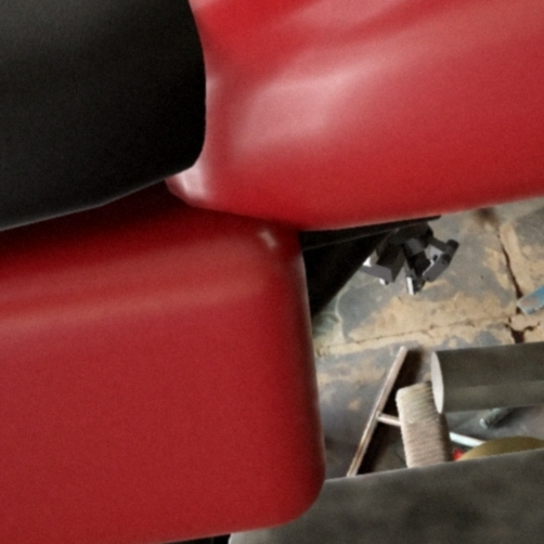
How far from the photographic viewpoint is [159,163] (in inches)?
30.85

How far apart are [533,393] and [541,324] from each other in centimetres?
69.4

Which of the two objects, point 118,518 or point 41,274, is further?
point 118,518

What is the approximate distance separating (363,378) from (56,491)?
0.81 meters

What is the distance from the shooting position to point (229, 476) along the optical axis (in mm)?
855

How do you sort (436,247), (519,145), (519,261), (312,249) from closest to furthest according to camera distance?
(519,145) → (312,249) → (436,247) → (519,261)

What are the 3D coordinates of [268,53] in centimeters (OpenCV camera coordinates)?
(-0.2, -10.7, 76.2)

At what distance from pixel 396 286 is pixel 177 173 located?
3.039 feet

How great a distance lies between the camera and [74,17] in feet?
2.62

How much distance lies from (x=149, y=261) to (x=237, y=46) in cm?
11.9

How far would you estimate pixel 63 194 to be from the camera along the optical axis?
0.77m

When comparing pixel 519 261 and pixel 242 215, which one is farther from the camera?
pixel 519 261

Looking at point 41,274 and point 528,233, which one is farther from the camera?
point 528,233

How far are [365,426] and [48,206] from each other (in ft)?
2.83

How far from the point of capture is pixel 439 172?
77.9 centimetres

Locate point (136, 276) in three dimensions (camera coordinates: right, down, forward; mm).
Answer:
(-69, 2, 794)

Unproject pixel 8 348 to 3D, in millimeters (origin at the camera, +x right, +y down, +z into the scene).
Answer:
(-134, 39, 799)

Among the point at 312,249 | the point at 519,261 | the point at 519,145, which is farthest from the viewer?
the point at 519,261

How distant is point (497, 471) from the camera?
106.5 cm

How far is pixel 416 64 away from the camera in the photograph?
746mm

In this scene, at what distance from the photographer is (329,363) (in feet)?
5.40

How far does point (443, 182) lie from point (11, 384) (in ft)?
0.80

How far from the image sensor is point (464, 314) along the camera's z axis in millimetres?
1678
